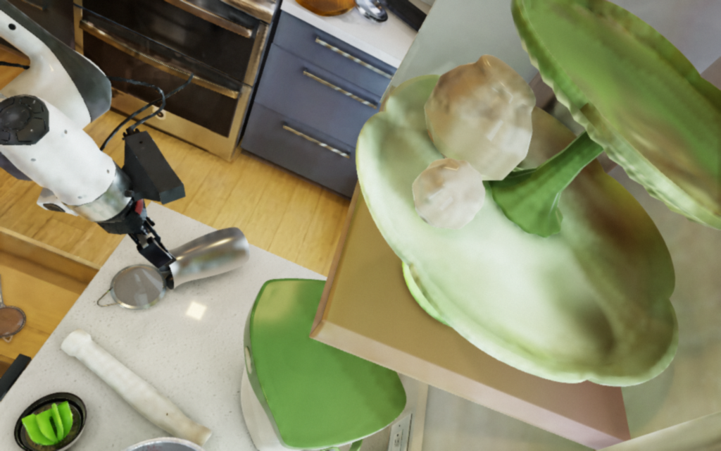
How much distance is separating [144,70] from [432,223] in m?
2.052

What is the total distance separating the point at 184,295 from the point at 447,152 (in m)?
0.704

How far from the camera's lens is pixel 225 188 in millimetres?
2276

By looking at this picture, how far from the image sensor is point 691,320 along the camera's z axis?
43.8 centimetres

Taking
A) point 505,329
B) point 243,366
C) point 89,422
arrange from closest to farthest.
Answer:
point 505,329, point 89,422, point 243,366

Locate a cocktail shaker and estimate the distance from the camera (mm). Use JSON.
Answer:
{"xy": [224, 258], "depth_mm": 912}

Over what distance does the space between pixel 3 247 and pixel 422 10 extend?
1911mm

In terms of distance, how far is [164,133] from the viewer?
2.247 m

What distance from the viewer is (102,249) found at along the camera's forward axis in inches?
72.90

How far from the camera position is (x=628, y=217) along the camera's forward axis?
0.456 meters

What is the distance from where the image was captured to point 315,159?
2.295 metres

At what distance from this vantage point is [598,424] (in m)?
0.438

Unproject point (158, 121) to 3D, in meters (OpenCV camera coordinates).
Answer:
(-0.944, -0.486, 2.199)

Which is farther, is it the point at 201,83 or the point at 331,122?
the point at 331,122

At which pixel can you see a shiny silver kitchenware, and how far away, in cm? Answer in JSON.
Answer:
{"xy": [369, 10], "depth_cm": 194.5}

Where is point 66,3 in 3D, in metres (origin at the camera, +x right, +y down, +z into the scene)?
(-1.196, -0.904, 1.912)

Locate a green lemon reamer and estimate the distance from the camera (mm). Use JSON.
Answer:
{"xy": [44, 425], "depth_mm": 656}

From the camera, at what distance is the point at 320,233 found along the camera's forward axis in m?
2.348

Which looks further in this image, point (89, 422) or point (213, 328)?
point (213, 328)

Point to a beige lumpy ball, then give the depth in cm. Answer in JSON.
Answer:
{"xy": [474, 119], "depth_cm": 34.0}

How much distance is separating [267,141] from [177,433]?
5.577ft

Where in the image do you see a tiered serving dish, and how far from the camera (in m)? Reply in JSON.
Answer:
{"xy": [669, 103], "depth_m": 0.309}

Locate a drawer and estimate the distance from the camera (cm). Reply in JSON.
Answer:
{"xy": [305, 96], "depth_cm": 204.5}
